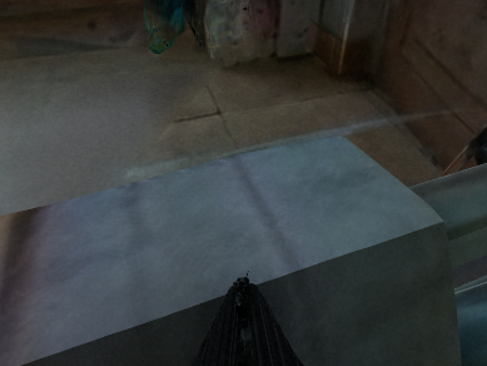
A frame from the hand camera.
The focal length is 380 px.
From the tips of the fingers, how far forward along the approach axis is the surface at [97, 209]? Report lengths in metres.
0.042 metres

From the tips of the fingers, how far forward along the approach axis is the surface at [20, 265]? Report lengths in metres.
0.019 metres

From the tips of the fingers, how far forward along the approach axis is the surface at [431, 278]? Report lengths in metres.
0.017 metres

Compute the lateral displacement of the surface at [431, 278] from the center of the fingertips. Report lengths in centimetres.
5.8 centimetres right

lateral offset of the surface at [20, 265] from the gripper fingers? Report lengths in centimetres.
6.7 centimetres left

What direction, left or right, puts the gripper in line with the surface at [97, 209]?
Left

